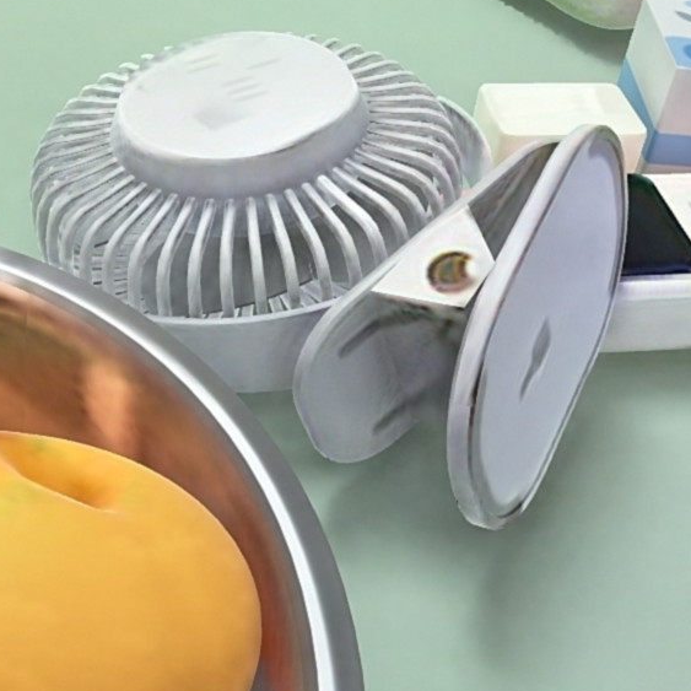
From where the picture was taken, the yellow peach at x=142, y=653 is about 161 mm away.
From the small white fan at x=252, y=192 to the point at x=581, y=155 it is 95 mm.
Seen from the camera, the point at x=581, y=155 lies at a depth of 292 mm.
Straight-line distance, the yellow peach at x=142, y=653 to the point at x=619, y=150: 220 mm.
